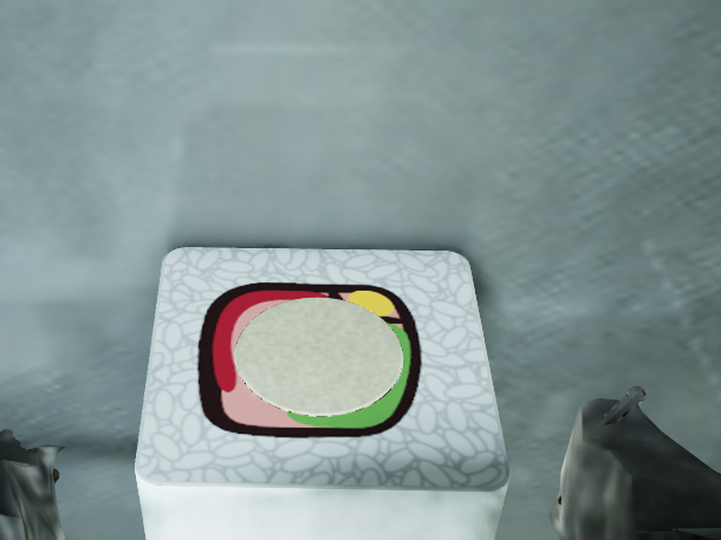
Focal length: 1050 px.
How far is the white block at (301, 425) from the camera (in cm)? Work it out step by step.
True size ≈ 3.7 cm
Edges: (140, 423), (501, 428)
Apparent size = √((501 - 140)² + (428 - 423)²) = 361 px
Distance from the camera = focal length · true size / apparent size = 1050 · 3.7 / 361 = 10.8 cm
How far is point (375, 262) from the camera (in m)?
0.127
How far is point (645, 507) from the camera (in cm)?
9.8
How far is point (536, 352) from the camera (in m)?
0.143
